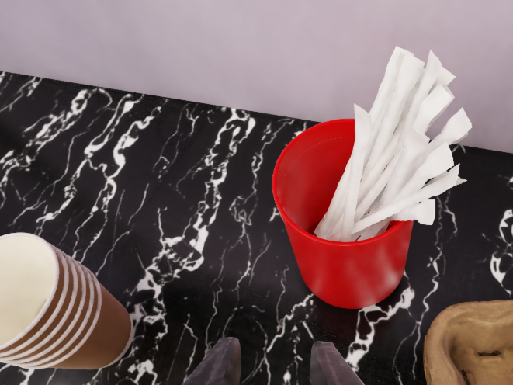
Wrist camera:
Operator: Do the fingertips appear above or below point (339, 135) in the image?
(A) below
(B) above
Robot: (A) below
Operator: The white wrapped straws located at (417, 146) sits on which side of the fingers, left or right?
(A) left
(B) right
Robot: (B) right
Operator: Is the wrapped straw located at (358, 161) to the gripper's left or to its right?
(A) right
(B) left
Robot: (A) right
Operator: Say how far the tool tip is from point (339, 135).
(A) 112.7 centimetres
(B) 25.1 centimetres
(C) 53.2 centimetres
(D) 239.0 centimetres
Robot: (B) 25.1 centimetres
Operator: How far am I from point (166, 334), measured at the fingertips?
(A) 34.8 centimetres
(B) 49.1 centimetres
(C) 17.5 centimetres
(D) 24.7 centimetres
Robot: (A) 34.8 centimetres
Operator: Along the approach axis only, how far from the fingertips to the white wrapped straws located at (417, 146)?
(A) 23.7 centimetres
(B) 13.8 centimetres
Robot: (B) 13.8 centimetres
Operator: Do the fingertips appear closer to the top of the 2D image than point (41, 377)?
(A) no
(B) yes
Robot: (B) yes
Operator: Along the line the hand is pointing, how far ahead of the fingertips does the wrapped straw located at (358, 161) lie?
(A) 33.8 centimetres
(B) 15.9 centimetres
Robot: (B) 15.9 centimetres
